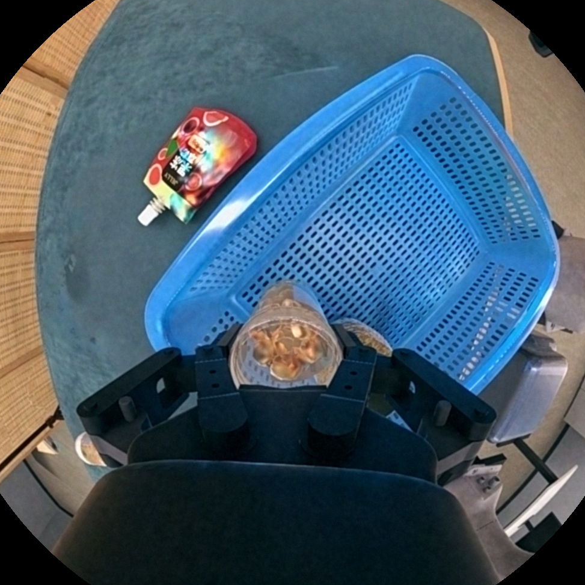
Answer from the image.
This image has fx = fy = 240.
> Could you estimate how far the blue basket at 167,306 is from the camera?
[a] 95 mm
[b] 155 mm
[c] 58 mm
b
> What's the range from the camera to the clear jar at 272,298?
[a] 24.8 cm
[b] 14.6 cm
b
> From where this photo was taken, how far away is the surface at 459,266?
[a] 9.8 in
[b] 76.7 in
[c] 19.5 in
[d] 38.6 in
a
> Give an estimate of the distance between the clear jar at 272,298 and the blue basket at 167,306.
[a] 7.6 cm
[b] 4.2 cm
a
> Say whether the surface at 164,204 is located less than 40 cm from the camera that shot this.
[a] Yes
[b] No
a
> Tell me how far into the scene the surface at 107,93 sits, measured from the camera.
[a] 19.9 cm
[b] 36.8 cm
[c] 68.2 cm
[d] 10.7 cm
a
